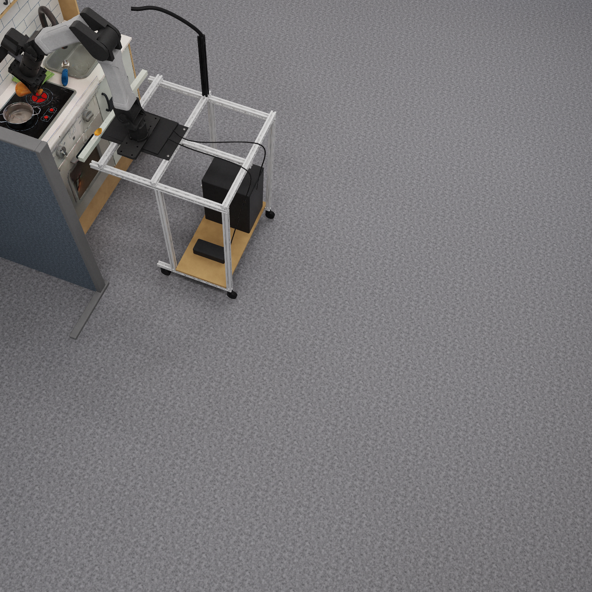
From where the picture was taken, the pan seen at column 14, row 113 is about 7 feet away.
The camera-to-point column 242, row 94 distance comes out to 10 feet.
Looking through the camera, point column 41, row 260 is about 8 feet away.
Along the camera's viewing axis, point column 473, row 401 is 8 feet out.
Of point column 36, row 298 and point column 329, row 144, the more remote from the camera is point column 329, row 144.
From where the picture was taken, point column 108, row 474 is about 7 feet away.
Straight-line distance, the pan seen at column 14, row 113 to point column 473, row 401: 7 feet.
